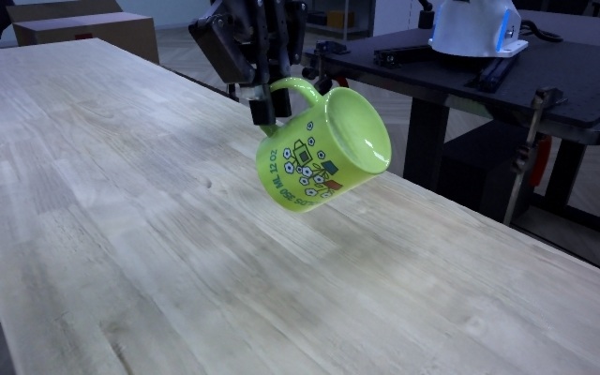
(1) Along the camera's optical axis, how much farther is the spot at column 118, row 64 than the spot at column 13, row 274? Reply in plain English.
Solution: The spot at column 118, row 64 sits deeper in the scene than the spot at column 13, row 274, by 31.2 inches.
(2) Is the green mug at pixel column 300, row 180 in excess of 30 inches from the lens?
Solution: no
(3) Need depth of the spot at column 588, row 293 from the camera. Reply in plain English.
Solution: The distance from the camera to the spot at column 588, row 293 comes out to 17.3 inches.
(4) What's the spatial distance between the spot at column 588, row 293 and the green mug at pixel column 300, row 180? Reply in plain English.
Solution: The distance of the spot at column 588, row 293 from the green mug at pixel column 300, row 180 is about 12.3 inches.
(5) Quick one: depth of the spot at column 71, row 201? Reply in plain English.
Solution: The depth of the spot at column 71, row 201 is 23.3 inches.
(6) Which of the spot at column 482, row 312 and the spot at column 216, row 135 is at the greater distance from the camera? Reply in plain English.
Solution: For the spot at column 482, row 312 versus the spot at column 216, row 135, the deeper object is the spot at column 216, row 135.
